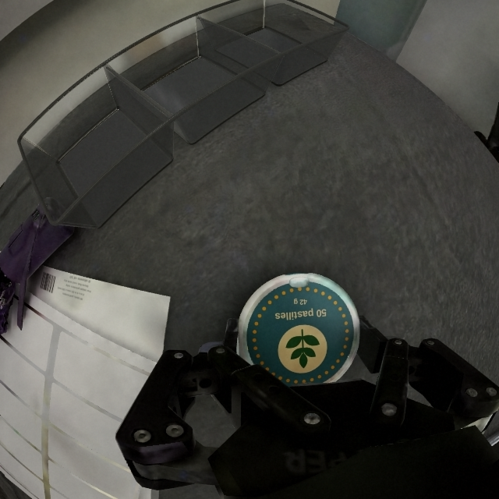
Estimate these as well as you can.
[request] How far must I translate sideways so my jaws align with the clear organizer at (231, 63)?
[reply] left: 5.0 cm
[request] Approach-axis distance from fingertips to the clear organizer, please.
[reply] around 8.2 cm
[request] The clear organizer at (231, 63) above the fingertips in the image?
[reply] yes
